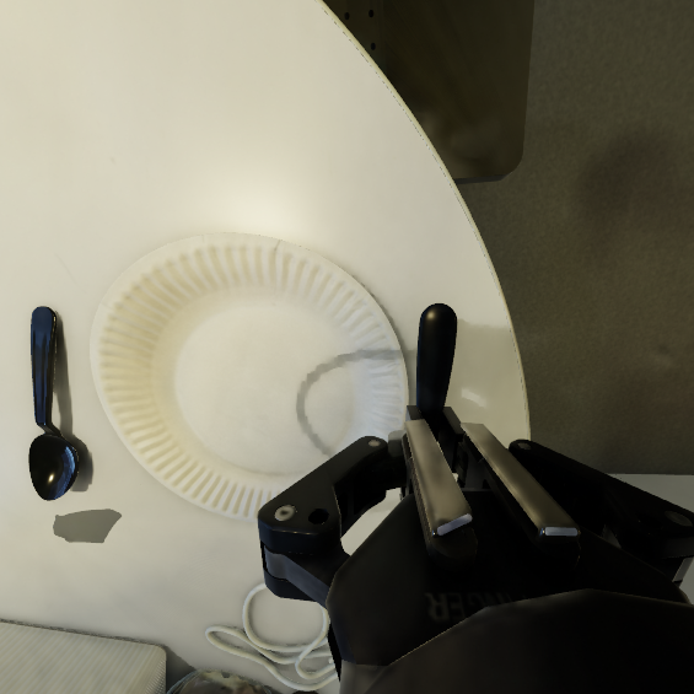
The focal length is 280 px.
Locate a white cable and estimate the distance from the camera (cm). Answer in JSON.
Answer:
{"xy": [248, 638], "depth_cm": 27.7}

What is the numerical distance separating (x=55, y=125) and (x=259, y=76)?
12.6 centimetres

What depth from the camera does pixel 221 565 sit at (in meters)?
0.266

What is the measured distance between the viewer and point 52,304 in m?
0.238

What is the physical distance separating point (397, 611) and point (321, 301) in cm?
17.9

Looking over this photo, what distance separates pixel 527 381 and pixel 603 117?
1.028 metres

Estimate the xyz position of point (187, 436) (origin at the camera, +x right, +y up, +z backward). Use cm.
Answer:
(-12.5, -8.1, -24.0)

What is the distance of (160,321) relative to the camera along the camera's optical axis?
21.7 cm

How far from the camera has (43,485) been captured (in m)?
0.254

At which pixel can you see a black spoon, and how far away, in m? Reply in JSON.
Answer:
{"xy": [53, 483], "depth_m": 0.255}

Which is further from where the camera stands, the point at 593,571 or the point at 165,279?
the point at 165,279

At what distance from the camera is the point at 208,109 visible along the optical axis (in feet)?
0.670

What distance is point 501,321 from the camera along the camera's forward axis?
19.7cm

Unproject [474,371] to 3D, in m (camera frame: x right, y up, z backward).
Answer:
(0.103, -0.024, -0.205)

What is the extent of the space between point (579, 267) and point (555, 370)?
0.456 m

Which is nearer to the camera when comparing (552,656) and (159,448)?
(552,656)

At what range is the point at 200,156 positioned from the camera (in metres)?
0.209

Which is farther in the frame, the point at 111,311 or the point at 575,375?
the point at 575,375

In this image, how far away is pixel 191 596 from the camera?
27.8 centimetres
